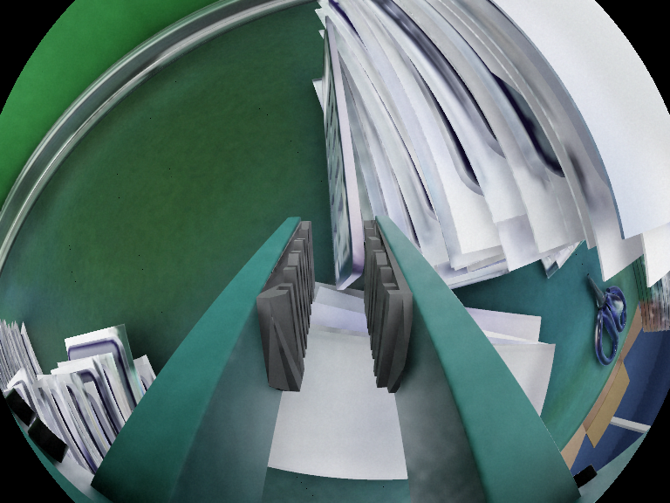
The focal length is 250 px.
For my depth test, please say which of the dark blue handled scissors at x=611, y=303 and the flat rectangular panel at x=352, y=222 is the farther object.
the dark blue handled scissors
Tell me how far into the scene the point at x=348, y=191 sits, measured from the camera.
7.6 cm
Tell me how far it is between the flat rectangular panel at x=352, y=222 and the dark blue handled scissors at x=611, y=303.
29.4 cm
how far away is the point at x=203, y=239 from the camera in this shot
15.4 cm
